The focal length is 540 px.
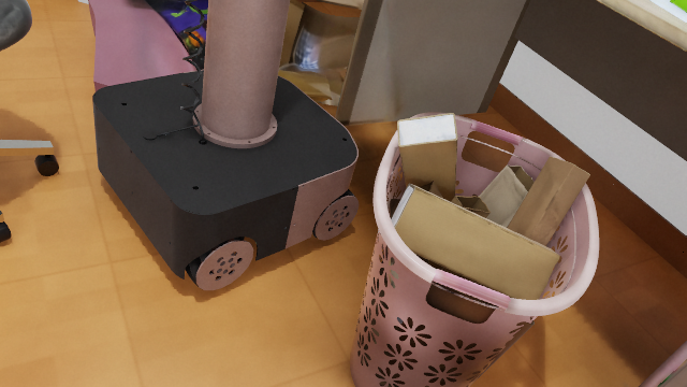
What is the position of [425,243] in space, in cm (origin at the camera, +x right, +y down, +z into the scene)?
(13.7, 8.3, 90.7)

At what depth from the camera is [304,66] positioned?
2110 mm

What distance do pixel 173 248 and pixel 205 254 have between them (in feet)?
0.219

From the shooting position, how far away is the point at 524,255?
92.8 centimetres

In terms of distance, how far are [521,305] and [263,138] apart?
69.5 cm

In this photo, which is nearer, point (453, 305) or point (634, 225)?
point (453, 305)

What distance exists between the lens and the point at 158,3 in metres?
1.890

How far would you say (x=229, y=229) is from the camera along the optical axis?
3.534ft

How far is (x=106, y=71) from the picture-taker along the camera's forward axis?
59.61 inches

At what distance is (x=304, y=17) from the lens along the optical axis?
76.82 inches

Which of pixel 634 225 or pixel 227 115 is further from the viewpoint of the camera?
pixel 634 225

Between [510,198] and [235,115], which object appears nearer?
[510,198]

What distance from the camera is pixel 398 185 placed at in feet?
3.601

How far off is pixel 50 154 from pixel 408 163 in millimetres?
916

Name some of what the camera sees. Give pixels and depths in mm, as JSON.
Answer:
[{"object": "pink plastic basket", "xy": [410, 273], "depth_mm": 810}, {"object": "brown cardboard box", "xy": [541, 215], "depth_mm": 973}]

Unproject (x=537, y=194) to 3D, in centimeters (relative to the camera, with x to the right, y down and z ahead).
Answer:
(35.9, 0.1, 100.8)

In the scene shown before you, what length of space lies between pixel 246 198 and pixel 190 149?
0.183 meters

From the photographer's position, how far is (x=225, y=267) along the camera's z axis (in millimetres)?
1147
